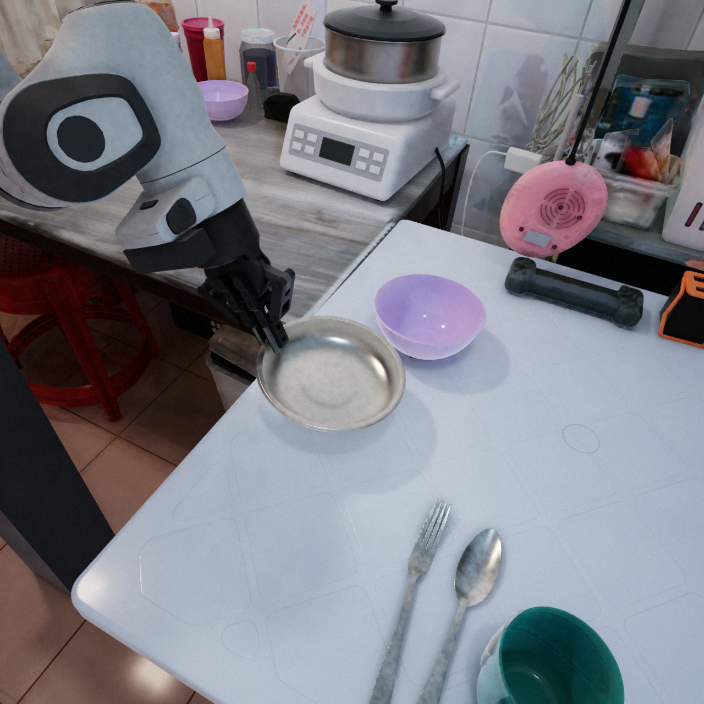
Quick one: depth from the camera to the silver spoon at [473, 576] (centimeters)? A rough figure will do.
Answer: 50
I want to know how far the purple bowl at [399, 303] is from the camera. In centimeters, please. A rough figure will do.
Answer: 75
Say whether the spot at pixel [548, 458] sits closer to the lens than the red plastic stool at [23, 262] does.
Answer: yes
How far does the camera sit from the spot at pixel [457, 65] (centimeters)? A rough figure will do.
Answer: 124
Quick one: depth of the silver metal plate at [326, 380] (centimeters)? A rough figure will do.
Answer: 60
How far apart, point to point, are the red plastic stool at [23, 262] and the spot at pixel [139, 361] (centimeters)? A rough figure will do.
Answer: 41
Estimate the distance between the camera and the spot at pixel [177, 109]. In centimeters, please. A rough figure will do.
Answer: 44
